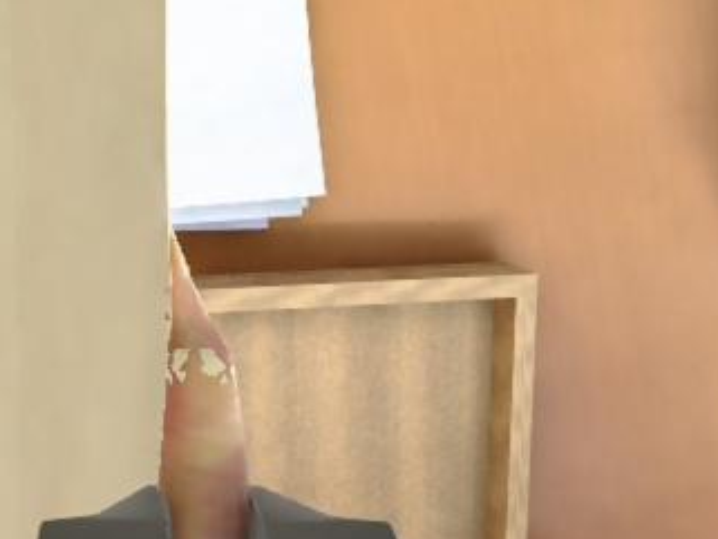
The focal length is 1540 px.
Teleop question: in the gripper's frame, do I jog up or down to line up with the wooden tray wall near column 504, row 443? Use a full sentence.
In the gripper's own frame, the vertical direction toward the wooden tray wall near column 504, row 443 is down.

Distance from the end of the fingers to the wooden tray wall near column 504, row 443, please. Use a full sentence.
The distance separating the wooden tray wall near column 504, row 443 from the fingertips is 39.2 centimeters.

